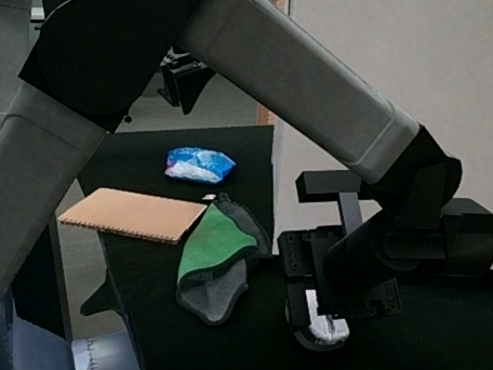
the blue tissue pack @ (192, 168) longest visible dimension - 5.1 inches
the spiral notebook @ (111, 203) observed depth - 34.7 inches
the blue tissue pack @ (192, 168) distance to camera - 39.7 inches
